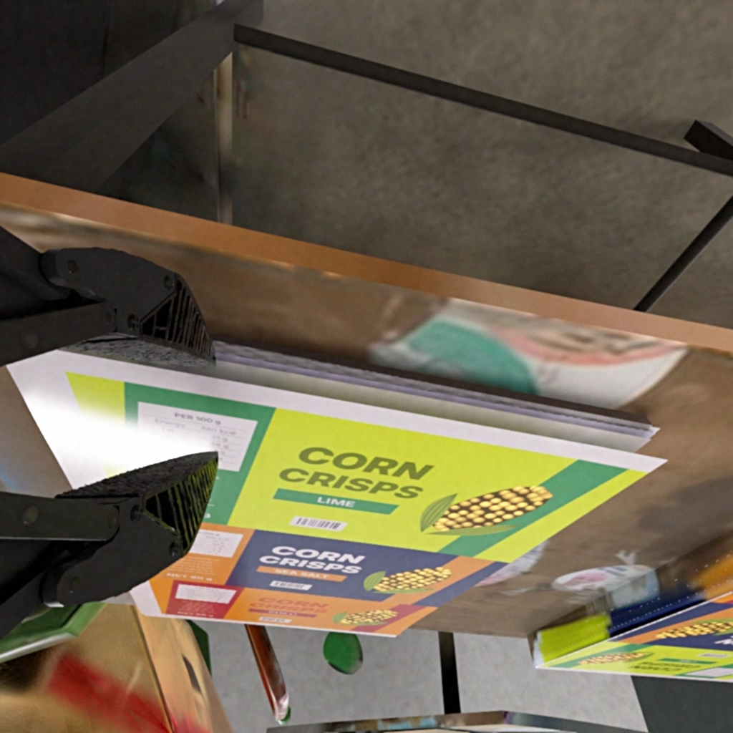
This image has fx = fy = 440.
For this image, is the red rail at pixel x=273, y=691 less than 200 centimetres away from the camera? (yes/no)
Yes.
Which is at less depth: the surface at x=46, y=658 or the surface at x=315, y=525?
surface at x=315, y=525
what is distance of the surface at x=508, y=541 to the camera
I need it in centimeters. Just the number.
31.4
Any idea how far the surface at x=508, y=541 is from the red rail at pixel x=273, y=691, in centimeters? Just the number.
72.0
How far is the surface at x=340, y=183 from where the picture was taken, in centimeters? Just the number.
88.4
